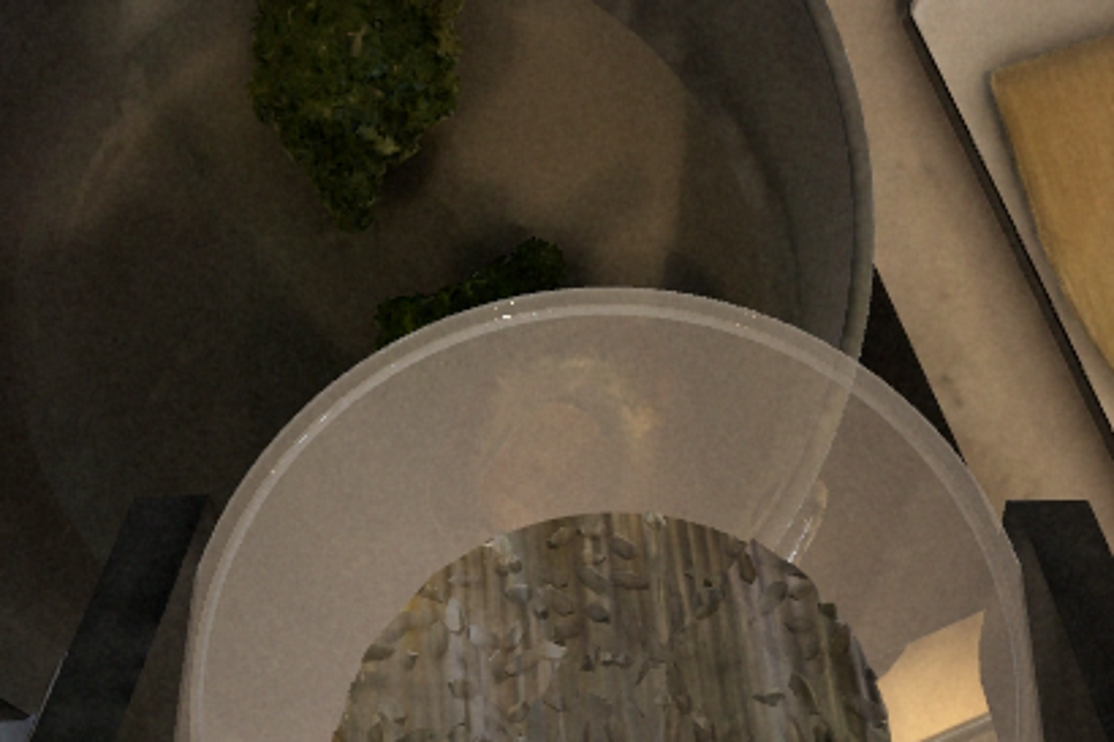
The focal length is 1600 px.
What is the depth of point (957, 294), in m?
0.435
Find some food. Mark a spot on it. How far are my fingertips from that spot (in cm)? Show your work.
Where the fingertips would meet: at (605, 542), depth ≈ 14.8 cm
Food: at (379, 66), depth ≈ 34.8 cm
Ahead = object depth − fingertip depth = 34.8 − 14.8 = 20.0 cm
Right of the fingertips ≈ -5.0 cm
Down from the fingertips ≈ -8.4 cm
Distance = √(ahead² + right² + down²) = √(20.0² + (-5.0)² + (-8.4)²) = 22.3 cm
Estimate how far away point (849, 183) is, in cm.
28.0
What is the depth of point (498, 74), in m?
0.389
